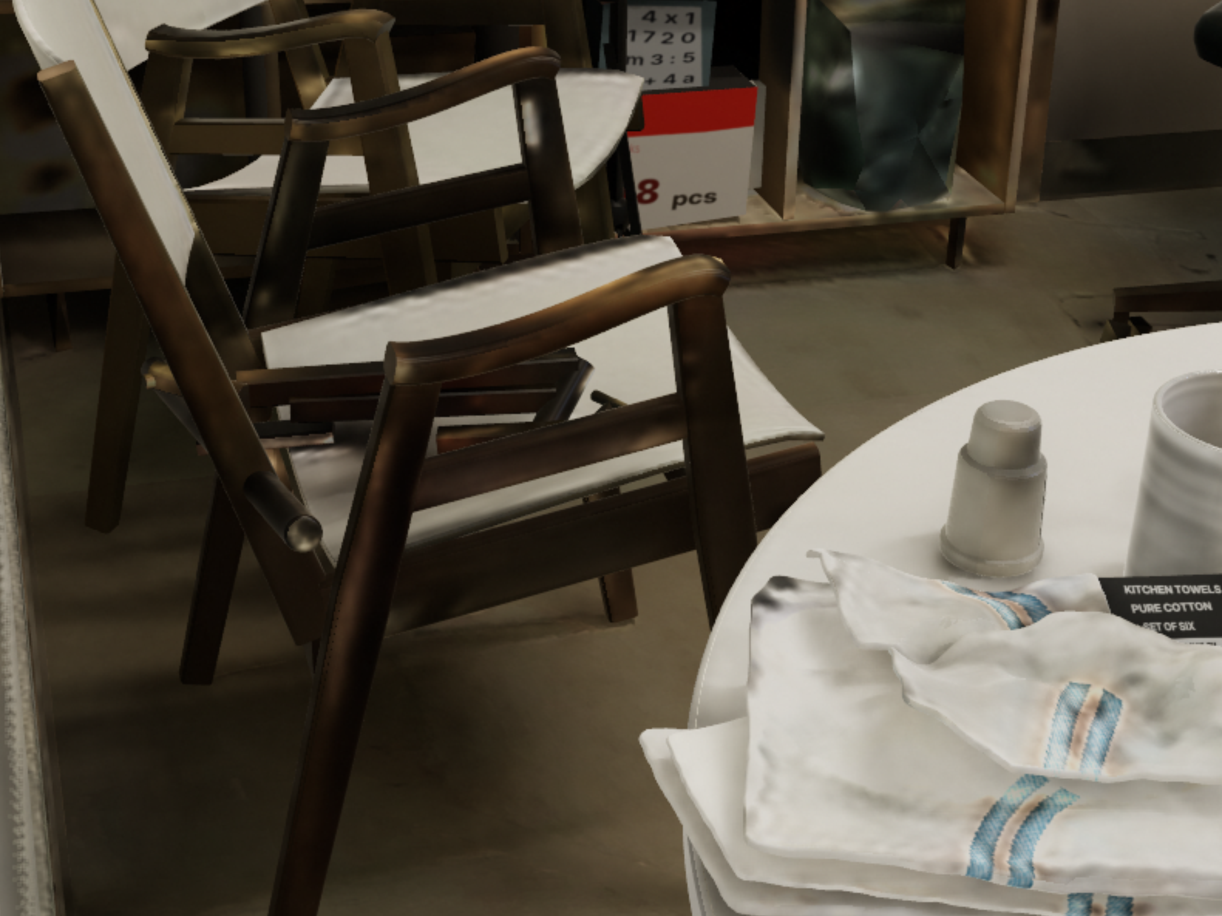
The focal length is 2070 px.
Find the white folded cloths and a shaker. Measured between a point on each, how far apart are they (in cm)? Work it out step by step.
White folded cloths: at (1023, 691), depth ≈ 69.7 cm
Shaker: at (975, 544), depth ≈ 87.8 cm
Gap in the image plane ≈ 4.2 cm
Depth gap = 87.8 − 69.7 = 18.1 cm
Straight-line distance = √(gap in the image plane² + depth gap²) = √(4.2² + 18.1²) = 18.6 cm
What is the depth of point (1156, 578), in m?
0.778
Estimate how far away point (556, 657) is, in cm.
213.7
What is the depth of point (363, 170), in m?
2.242
